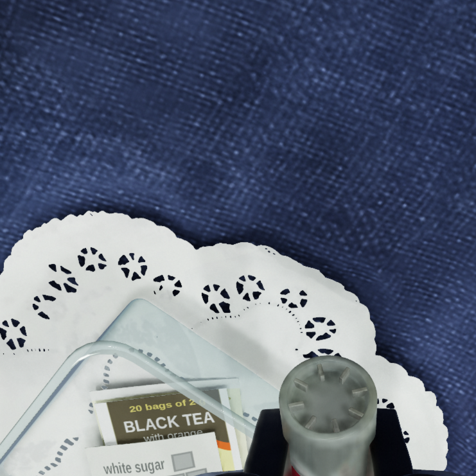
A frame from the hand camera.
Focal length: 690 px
How far from the tips of my gripper is the clear plastic container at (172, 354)? Tell me briefly. roughly 123 millimeters
Should the hand be moved left or right to match up with the white doily at (273, 347)? Tell me briefly. Left, judging by the image.
Could you estimate how far the white doily at (273, 347) is from the camera? Tell me briefly. Somewhere near 294 millimeters.
